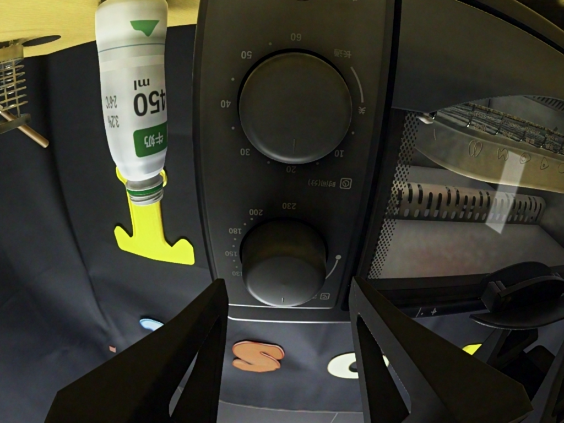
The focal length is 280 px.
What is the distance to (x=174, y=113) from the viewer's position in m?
0.576

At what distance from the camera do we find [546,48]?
0.071 metres

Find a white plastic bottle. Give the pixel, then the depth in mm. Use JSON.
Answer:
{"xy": [134, 141], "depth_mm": 213}

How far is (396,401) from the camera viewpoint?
0.075 meters

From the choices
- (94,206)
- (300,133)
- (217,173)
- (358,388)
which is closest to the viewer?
(300,133)

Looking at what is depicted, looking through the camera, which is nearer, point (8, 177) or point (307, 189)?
point (307, 189)

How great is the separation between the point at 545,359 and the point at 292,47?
0.269 meters

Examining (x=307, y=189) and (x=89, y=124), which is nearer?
(x=307, y=189)

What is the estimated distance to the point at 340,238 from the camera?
118 mm

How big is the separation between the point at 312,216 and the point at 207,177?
44 millimetres

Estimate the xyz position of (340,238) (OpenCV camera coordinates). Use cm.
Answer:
(2.5, 1.2, 11.8)

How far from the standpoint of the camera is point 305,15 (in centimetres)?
7.7

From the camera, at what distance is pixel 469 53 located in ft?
0.259

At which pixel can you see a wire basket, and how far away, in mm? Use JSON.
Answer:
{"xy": [12, 56], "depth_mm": 174}

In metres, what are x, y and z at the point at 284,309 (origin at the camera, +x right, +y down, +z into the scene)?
(0.001, 0.051, 0.141)

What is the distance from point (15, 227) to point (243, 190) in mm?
944

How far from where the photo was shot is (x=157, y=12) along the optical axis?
0.567ft

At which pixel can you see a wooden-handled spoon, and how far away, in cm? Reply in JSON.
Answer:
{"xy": [39, 140], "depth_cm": 28.5}

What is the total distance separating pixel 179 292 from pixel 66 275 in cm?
48.7

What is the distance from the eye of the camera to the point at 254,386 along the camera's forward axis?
45.21 inches
